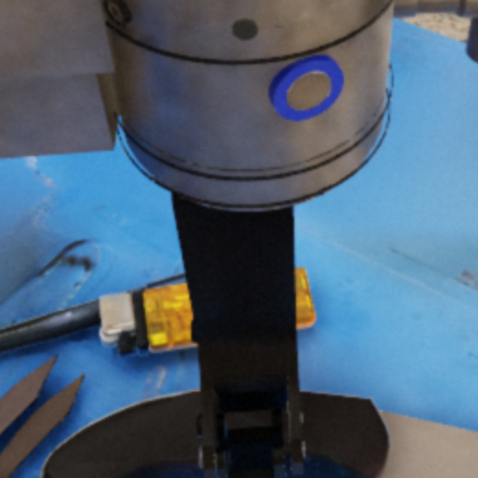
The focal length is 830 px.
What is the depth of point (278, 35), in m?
0.133
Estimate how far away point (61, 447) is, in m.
0.272
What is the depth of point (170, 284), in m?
0.332
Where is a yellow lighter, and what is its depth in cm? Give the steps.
Location: (136, 315)
Edges: (141, 290), (149, 349)
Size in pixels = √((149 − 141)² + (349 − 290)²) = 60 px
Physical size ≈ 2.2 cm
Distance = focal length × physical size / size in pixels = 830 × 2.2 / 60 = 30.4 cm
